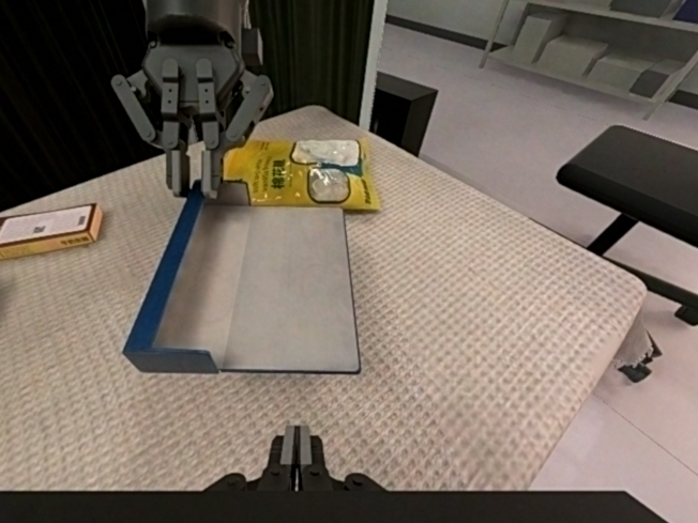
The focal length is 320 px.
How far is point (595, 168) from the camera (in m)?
0.903
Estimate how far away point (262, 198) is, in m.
0.424
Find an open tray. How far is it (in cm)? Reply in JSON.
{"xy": [243, 291], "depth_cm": 23.7}
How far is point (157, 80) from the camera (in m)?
0.256
